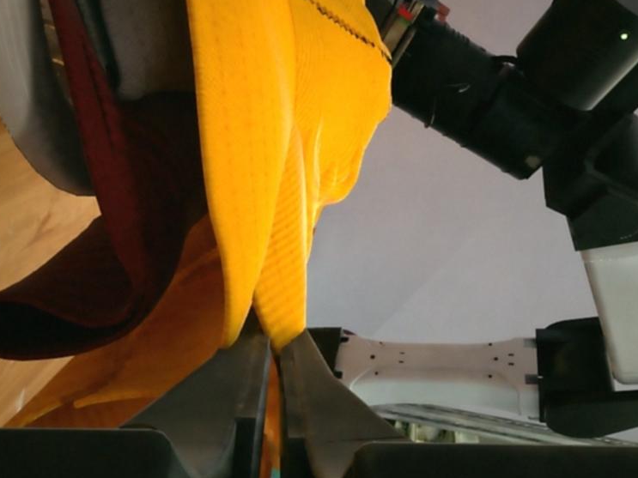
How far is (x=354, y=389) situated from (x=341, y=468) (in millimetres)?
570

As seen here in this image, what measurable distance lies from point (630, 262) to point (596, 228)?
0.063 meters

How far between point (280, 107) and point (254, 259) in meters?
0.034

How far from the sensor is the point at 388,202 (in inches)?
35.93

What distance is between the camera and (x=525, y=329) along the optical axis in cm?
96.2

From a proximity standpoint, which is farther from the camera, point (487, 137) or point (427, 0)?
point (487, 137)

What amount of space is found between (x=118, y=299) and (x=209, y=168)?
0.036 meters

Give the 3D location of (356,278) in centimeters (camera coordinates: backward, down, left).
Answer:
(-97.2, 6.2, -5.9)

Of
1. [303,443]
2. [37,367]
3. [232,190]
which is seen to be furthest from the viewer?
[37,367]

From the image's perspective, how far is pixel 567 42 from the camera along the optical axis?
0.328 metres

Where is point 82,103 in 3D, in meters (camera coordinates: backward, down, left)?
(-0.098, -0.021, 0.038)

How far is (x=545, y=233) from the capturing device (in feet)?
2.935

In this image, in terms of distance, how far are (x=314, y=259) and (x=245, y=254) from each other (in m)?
0.859

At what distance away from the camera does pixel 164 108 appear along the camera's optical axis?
0.132 m

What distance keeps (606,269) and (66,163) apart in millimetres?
409

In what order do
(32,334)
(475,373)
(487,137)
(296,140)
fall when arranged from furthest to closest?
(475,373) > (487,137) > (296,140) > (32,334)

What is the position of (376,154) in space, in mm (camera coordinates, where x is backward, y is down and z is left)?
(-885, -121, -82)

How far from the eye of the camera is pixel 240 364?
10.4 cm

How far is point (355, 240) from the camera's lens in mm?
946

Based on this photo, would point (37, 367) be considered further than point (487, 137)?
No

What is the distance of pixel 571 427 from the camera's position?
0.564 m

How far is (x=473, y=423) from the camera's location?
1.058 m

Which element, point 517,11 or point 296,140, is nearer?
point 296,140
